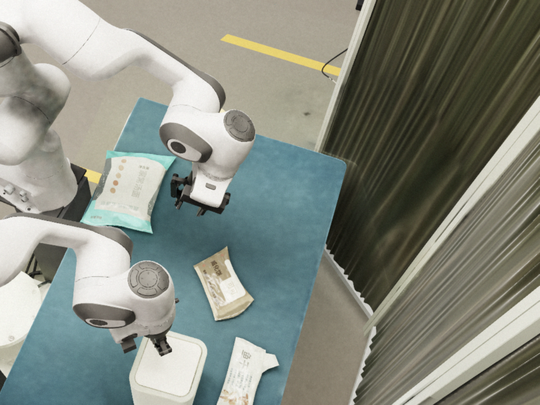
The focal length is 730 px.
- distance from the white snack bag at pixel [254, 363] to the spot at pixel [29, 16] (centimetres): 92
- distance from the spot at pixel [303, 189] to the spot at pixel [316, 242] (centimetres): 16
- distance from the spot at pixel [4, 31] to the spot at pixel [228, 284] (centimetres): 82
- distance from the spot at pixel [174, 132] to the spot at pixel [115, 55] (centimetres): 18
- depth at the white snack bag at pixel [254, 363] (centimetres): 172
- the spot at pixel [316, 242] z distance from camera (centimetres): 191
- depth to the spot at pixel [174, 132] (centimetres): 138
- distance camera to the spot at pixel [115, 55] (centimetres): 130
